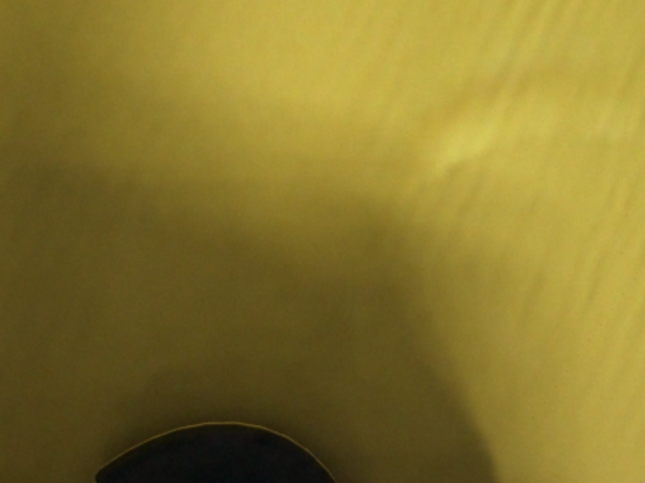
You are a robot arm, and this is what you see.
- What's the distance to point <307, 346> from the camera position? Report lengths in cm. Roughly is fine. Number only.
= 11
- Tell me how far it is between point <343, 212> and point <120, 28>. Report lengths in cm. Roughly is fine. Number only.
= 4
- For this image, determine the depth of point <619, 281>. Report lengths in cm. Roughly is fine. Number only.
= 11
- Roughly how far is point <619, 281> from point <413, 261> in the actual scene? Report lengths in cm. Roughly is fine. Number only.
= 3
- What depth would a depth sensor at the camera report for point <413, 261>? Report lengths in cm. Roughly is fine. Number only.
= 11
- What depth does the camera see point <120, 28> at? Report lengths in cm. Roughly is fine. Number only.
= 11
